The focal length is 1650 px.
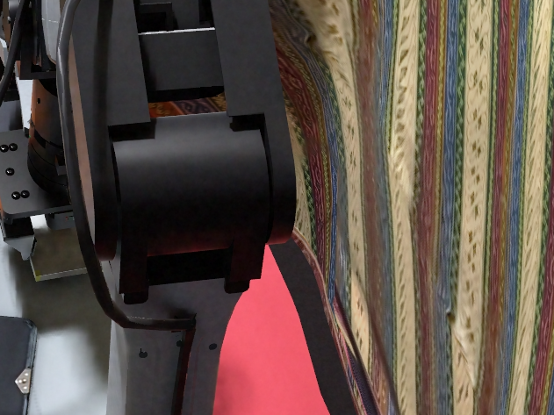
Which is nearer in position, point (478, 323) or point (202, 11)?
point (202, 11)

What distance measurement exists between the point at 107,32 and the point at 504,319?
1.624 ft

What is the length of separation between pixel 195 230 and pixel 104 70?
0.08 meters

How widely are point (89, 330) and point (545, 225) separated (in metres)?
0.32

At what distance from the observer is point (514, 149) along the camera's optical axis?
42.59 inches

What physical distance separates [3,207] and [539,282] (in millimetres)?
349

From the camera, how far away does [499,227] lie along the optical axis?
112.2cm

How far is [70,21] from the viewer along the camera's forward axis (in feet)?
2.23

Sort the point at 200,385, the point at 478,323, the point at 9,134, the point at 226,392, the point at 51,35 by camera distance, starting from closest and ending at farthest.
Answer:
the point at 200,385 < the point at 51,35 < the point at 9,134 < the point at 478,323 < the point at 226,392

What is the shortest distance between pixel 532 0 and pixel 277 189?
14.39 inches

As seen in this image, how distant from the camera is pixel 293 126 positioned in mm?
1473

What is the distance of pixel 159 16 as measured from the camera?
758 millimetres

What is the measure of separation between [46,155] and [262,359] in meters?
0.39

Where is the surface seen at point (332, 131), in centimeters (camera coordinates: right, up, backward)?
(4.8, 6.6, -143.1)

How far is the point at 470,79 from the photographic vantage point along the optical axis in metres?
1.14

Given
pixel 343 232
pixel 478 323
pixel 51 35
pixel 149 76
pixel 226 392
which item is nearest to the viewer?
pixel 149 76

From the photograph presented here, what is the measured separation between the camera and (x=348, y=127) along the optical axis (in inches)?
55.07

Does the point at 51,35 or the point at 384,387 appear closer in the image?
the point at 51,35

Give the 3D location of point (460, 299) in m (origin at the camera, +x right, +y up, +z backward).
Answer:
(0.134, -0.067, -1.206)

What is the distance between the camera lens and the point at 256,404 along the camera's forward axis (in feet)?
4.41

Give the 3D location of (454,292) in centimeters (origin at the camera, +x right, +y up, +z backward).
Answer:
(13.0, -6.3, -121.6)

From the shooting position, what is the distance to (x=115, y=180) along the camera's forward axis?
28.19 inches
